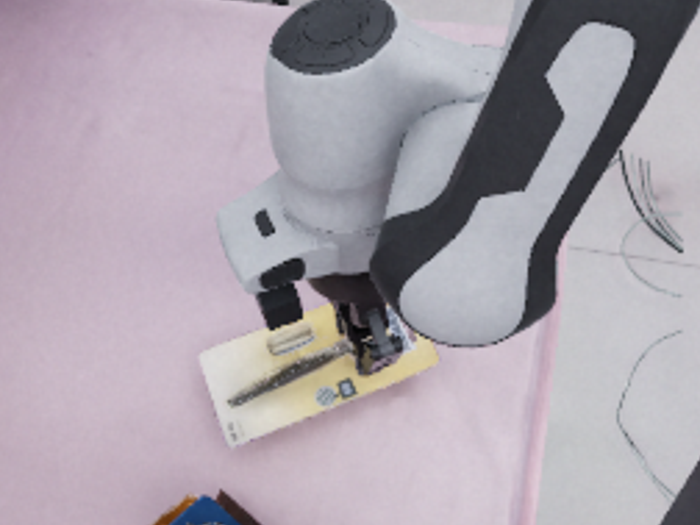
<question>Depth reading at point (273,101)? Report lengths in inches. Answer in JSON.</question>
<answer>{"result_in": 20.4}</answer>
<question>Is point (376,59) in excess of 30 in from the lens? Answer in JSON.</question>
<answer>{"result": false}</answer>
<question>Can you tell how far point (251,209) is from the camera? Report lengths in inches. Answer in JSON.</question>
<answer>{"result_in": 24.4}</answer>
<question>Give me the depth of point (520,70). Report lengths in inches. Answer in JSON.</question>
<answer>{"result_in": 14.8}</answer>
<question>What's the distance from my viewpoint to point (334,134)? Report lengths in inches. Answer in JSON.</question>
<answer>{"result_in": 20.1}</answer>
